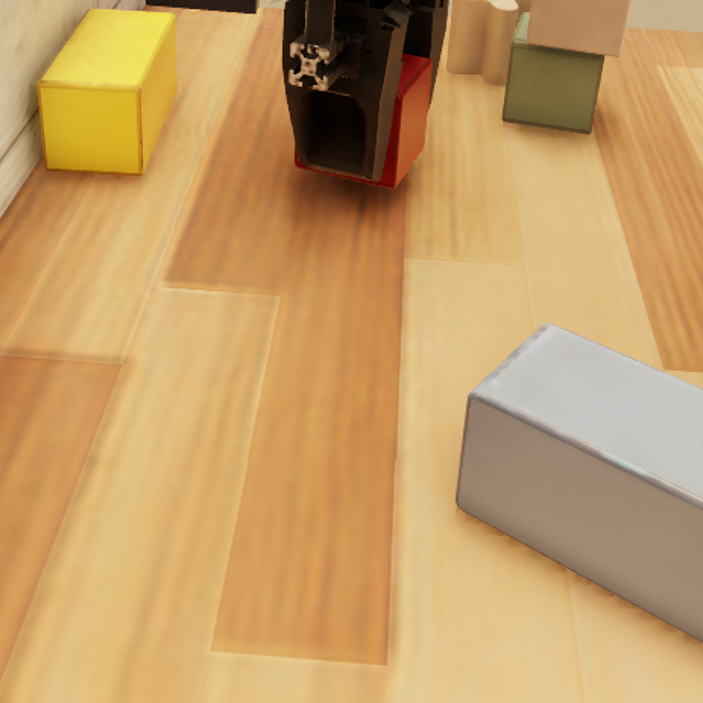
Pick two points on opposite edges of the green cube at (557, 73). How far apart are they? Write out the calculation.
Actual size ≈ 2.9 cm
Edges: (508, 66), (601, 81)
Size in the image = √((601 − 508)² + (81 − 66)²) = 94 px
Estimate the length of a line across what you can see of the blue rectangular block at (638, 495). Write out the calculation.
Actual size ≈ 4.0 cm
Edges: (595, 583), (694, 384)
Size in the image = √((694 − 595)² + (583 − 384)²) = 222 px
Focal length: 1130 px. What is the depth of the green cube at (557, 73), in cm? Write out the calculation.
Distance from the camera = focal length × actual size / size in the image = 1130 × 2.9 / 94 = 34.9 cm
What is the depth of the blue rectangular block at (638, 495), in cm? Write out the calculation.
Distance from the camera = focal length × actual size / size in the image = 1130 × 4.0 / 222 = 20.4 cm
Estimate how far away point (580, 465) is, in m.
0.19
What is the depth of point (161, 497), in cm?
21.5
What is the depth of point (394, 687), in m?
0.18
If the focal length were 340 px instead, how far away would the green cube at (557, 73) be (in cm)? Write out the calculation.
Distance from the camera = focal length × actual size / size in the image = 340 × 2.9 / 94 = 10.5 cm
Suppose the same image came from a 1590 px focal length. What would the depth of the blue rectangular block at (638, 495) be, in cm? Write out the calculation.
Distance from the camera = focal length × actual size / size in the image = 1590 × 4.0 / 222 = 28.6 cm
